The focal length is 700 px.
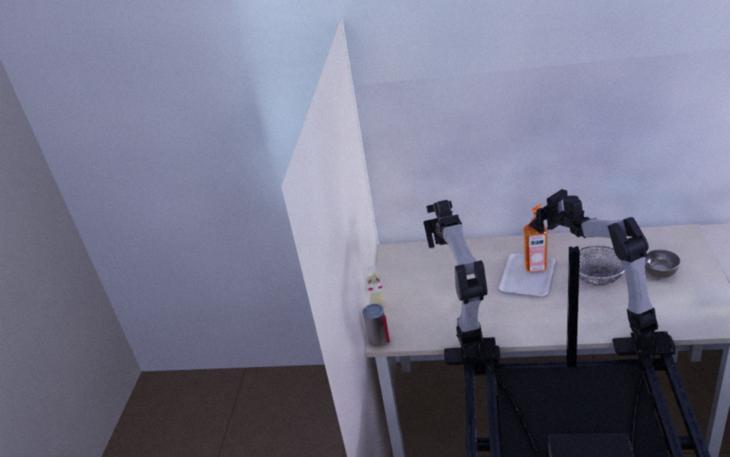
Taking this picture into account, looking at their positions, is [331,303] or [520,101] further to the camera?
[520,101]

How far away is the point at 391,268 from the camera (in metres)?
3.055

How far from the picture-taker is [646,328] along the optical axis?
241.5 centimetres

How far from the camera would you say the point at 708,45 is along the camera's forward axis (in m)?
2.569

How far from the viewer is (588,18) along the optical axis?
2552mm

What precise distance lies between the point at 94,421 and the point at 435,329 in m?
1.785

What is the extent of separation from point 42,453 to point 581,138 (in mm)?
2589

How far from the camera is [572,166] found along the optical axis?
290.1 cm

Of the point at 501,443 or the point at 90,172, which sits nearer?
the point at 501,443

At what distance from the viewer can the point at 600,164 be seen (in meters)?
2.886

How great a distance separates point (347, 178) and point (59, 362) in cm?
161.1

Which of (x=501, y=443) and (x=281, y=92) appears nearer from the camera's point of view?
(x=501, y=443)

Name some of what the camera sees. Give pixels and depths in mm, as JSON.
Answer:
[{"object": "large silver container", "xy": [585, 279], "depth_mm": 2738}, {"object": "bottle", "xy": [376, 280], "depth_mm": 2765}, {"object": "grey bowl", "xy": [655, 266], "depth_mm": 2783}, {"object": "white tray", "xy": [541, 283], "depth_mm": 2829}, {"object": "grey cylindrical container", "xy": [371, 315], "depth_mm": 2591}]

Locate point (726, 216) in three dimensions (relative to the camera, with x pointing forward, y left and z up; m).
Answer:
(2.975, -1.537, 0.050)

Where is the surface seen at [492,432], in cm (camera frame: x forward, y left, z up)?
(221.7, -40.3, -64.4)

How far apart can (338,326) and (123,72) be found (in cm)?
144.3

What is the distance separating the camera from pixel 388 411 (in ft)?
9.425

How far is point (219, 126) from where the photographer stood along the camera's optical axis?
9.638ft
